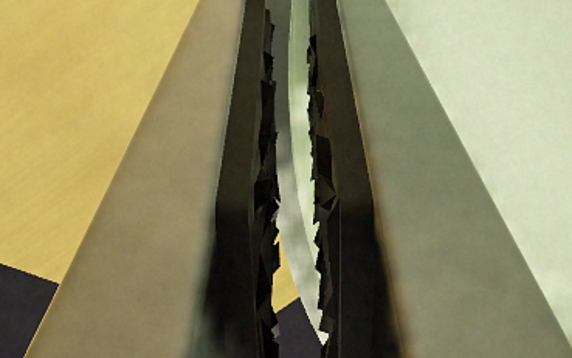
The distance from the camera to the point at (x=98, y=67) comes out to 0.331 m.
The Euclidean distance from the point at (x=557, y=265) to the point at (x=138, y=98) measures 0.254 m.
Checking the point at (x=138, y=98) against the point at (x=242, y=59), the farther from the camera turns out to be the point at (x=138, y=98).
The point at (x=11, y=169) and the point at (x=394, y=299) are 0.352 m apart.
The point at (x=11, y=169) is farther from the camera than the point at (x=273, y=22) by 0.282 m.
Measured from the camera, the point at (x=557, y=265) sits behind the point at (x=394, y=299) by 0.116 m.
